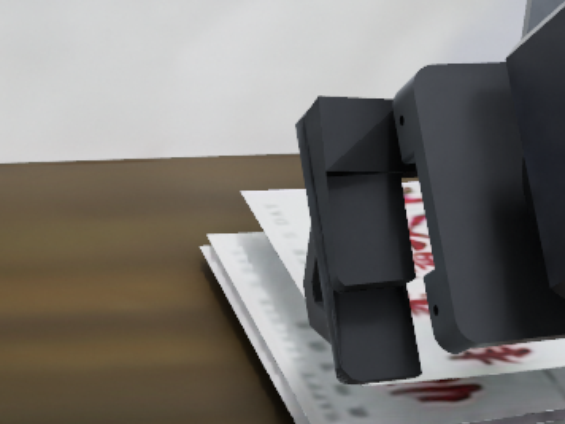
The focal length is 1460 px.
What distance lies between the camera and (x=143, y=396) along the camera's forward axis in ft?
1.372

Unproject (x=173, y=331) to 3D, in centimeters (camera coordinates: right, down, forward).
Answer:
(-3.3, 3.7, 44.9)

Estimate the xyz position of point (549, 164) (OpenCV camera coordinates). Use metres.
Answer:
(0.055, -0.010, 0.299)

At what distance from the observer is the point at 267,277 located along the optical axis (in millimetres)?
464

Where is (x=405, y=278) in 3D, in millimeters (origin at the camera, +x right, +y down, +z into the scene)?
(29, 16, 340)

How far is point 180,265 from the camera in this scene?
1.584 feet

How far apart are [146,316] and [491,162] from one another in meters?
0.160

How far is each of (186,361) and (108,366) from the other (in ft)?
0.076

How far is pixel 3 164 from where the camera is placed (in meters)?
0.532

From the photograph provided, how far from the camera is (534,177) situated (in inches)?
12.03

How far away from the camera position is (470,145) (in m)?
0.329

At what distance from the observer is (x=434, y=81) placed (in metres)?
0.331

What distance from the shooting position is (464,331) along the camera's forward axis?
31.5 cm

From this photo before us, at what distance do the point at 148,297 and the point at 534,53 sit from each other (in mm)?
197

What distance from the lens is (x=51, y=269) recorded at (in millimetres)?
473
